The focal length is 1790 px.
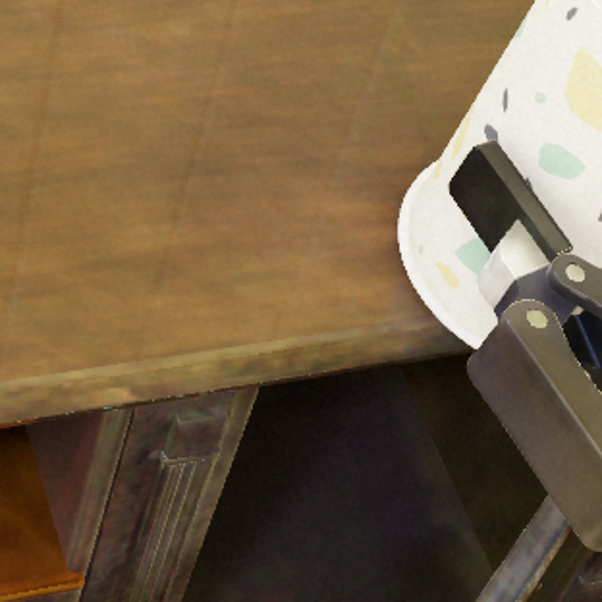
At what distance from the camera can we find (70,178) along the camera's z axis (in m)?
0.510

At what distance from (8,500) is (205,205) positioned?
0.427ft

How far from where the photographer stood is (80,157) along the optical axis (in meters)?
0.516

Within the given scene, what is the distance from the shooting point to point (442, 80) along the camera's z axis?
1.876 ft

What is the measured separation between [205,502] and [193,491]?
13 millimetres

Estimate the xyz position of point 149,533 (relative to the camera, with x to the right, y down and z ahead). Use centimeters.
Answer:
(-4.7, 7.2, 56.2)

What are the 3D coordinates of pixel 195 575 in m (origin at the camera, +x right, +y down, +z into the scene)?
(-0.042, 0.109, 0.724)

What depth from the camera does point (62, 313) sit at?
0.480 metres

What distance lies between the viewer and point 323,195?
0.528 meters

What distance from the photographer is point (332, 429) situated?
78.4cm

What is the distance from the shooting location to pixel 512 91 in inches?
18.38

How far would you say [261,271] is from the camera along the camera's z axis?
0.505 meters

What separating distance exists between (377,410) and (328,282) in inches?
11.58

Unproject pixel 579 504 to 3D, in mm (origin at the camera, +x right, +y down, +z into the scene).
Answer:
(67, 49, 436)

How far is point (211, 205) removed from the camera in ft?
1.693
